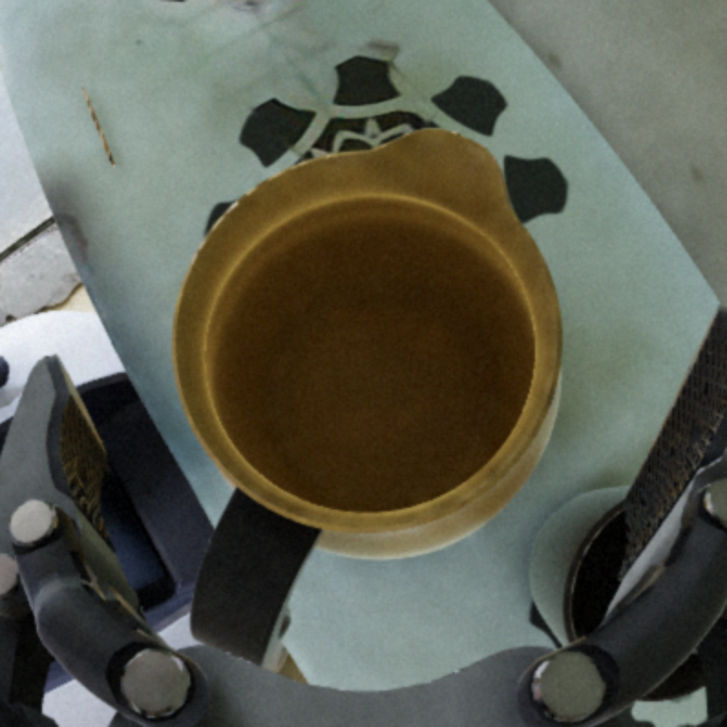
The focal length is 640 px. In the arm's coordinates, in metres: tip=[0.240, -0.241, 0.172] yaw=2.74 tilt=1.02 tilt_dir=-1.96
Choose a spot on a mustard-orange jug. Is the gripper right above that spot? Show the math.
Mustard-orange jug: pixel (355, 402)
Where the gripper would land: (391, 396)
Error right in the picture ≈ -0.015 m
Error up in the picture ≈ -0.003 m
Picture right, in the arm's axes = (cos(yaw), sin(yaw)) = (cos(2.74), sin(2.74)) = (-0.920, 0.391)
Picture up, in the arm's axes = (-sin(yaw), cos(yaw)) = (-0.391, -0.920)
Move = error right × picture right + error up × picture up = -0.015 × (-0.920, 0.391) + (-0.003) × (-0.391, -0.920) = (0.015, -0.003) m
Target = tip + move = (0.240, -0.241) + (0.015, -0.003) = (0.255, -0.244) m
Distance to move = √(0.015² + (-0.003)²) = 0.015 m
Lined up (within 0.02 m)? 0.015 < 0.02, so yes
